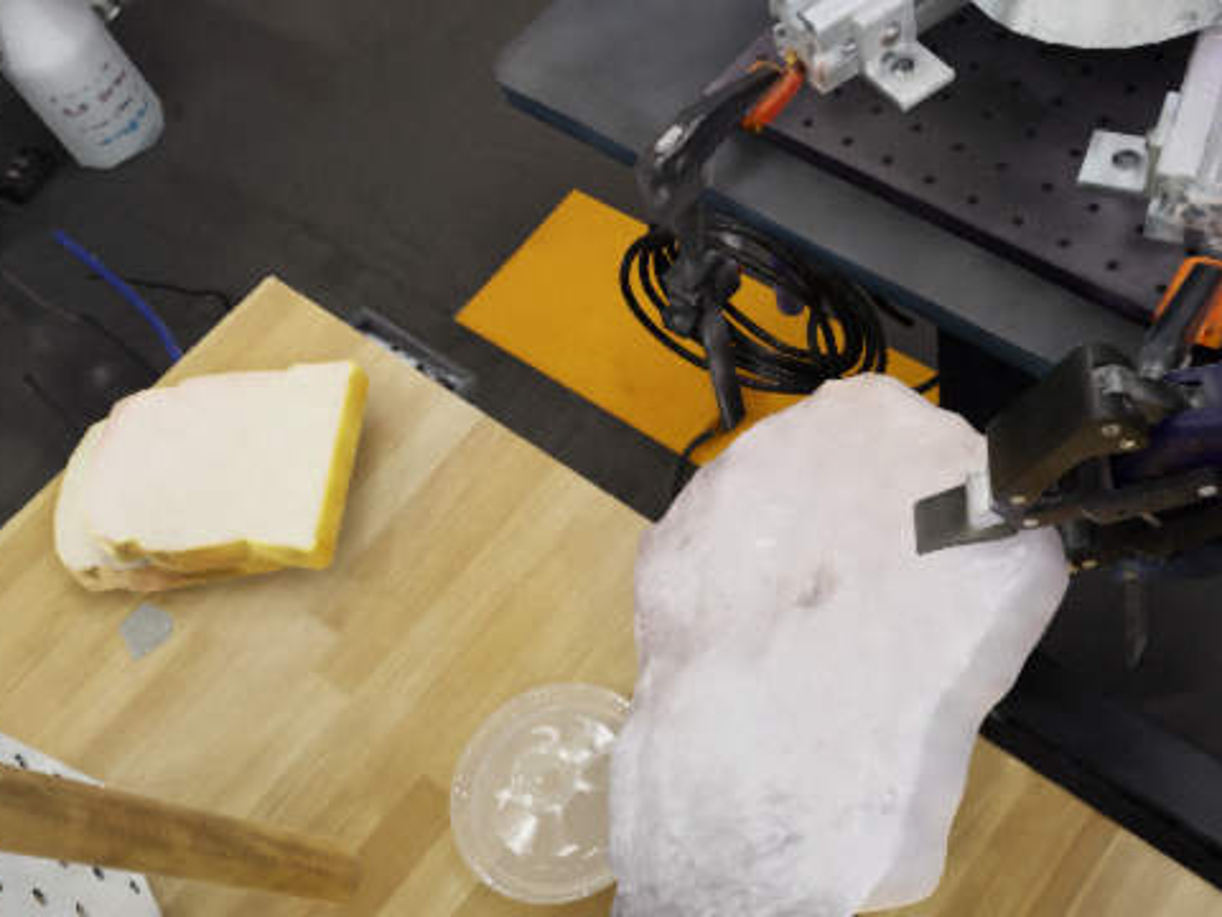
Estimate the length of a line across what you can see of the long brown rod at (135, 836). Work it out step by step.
Actual size ~ 2.3 cm
Edge pixels: (127, 873), (145, 795)
Apparent size = sqrt((145 - 127)**2 + (873 - 795)**2) = 80 px
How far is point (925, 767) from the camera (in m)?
0.425
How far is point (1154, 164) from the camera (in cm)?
58.9
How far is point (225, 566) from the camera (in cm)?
63.0
